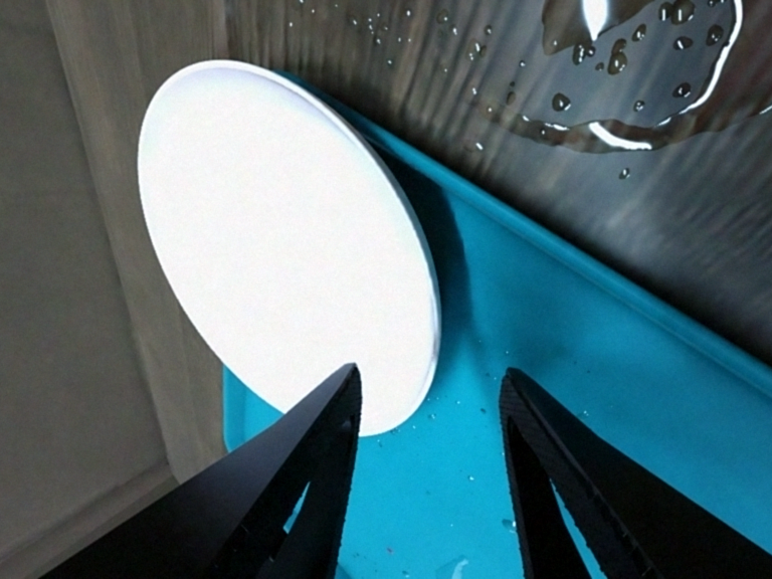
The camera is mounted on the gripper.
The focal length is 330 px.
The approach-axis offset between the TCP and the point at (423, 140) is 63 millimeters.
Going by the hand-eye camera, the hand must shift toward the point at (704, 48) up.
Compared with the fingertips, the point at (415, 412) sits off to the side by 7 millimeters to the left.
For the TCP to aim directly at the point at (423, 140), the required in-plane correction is 4 millimeters to the left and 63 millimeters up.
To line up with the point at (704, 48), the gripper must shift right.
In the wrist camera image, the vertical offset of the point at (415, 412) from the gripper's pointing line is 73 millimeters down.
